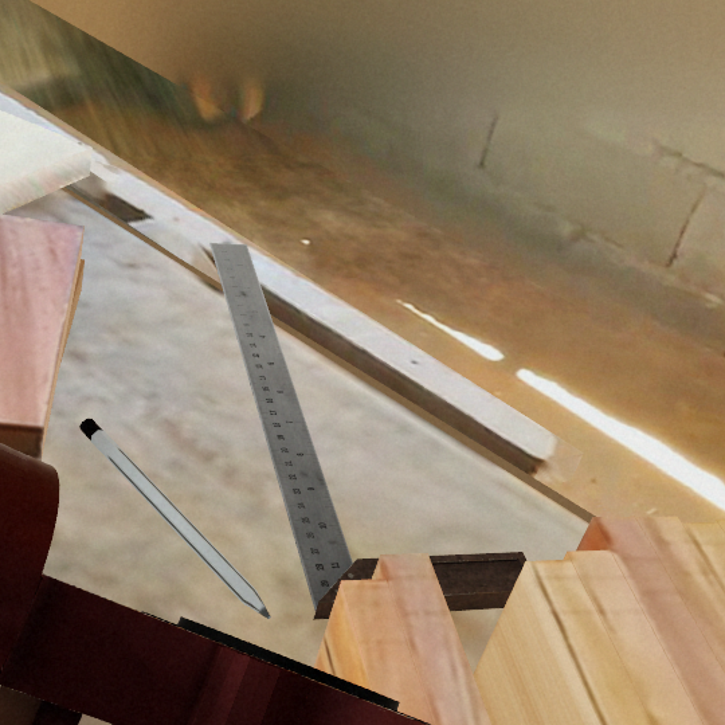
<question>Between the steel ruler at (266, 380) and the spot at pixel (713, 651), what's closest to the camera? Answer in a sentence.</question>
<answer>Of the steel ruler at (266, 380) and the spot at pixel (713, 651), nearest the camera position is the spot at pixel (713, 651).</answer>
<question>need distance the steel ruler at (266, 380) to the wooden block at (706, 591)
(Unit: millimetres) Answer in a sentence.</question>
<answer>Taking depth into account, the steel ruler at (266, 380) and the wooden block at (706, 591) are 268 millimetres apart.</answer>
<question>The wooden block at (706, 591) — depth? (Unit: millimetres) Answer in a sentence.</question>
<answer>The wooden block at (706, 591) lies at roughly 472 millimetres from the camera.</answer>
<question>How much distance separates the camera from the spot at pixel (698, 588)? (Unit: millimetres) Answer in a sentence.</question>
<answer>Seen from the camera, the spot at pixel (698, 588) lies at a depth of 472 millimetres.</answer>
